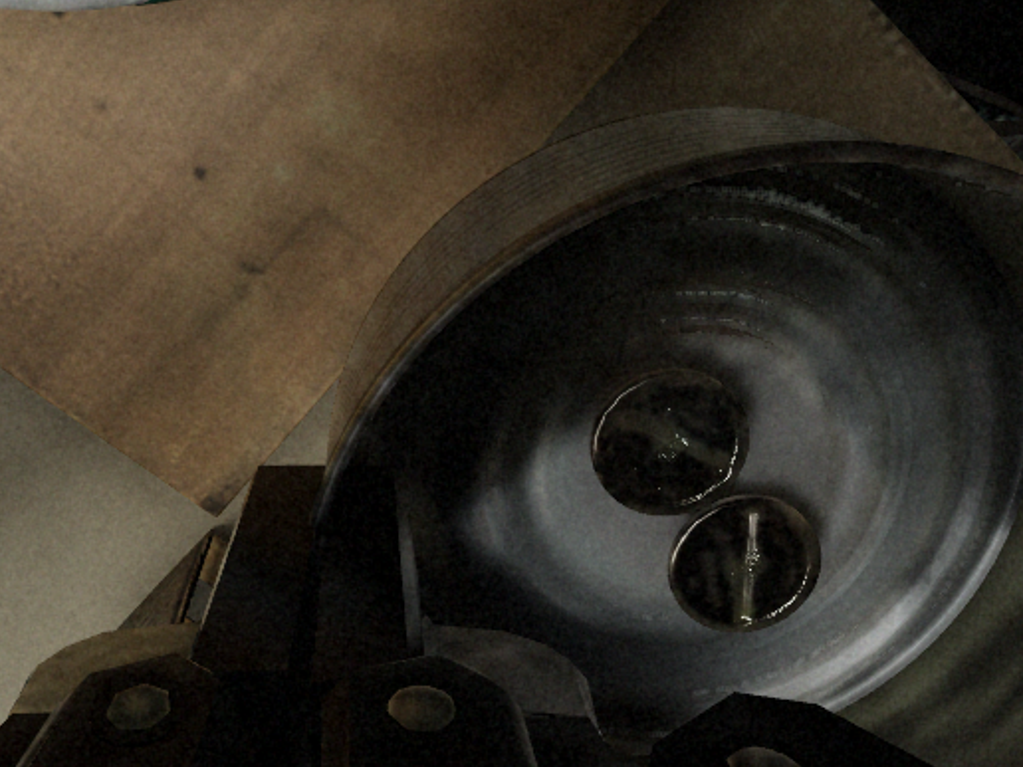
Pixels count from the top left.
A grasp on the coin near [635, 454] requires a jaw opening of about 18 mm.
Looking through the camera, the coin near [635, 454] is about 127 mm away.
